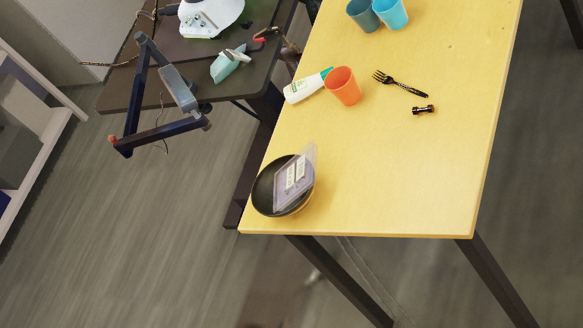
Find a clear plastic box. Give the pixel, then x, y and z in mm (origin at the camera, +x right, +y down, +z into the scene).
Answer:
[300,176], at (22, 29, 1812)

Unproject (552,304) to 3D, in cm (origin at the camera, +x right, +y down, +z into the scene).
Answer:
(73.4, 39.7, 222.6)

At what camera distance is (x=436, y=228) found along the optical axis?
165.5cm

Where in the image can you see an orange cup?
(341,83)

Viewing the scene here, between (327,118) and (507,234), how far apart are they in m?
0.780

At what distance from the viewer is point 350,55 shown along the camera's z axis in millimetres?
2103

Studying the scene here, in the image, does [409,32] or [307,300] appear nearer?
[409,32]

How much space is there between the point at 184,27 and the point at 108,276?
51.23 inches

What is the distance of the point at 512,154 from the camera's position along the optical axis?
258.2 centimetres

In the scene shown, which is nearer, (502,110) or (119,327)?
(502,110)

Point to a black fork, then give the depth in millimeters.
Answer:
[423,94], 1884 millimeters

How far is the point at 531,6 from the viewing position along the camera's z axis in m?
2.911

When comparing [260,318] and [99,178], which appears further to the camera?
[99,178]

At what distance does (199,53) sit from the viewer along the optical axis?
7.618 ft

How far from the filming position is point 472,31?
1.928 m

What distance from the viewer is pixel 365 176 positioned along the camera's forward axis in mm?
1834

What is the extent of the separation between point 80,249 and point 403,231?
2.092 m

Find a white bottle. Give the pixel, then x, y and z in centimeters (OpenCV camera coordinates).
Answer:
[307,84], at (4.3, -20.7, 206.1)

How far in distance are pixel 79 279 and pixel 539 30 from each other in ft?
6.815

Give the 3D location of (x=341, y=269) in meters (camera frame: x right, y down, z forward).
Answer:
(0.139, 0.290, 2.179)

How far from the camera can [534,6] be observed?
2.904m

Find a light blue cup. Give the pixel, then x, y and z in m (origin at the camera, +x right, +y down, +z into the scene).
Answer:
(394,7), at (0.260, -0.394, 1.997)
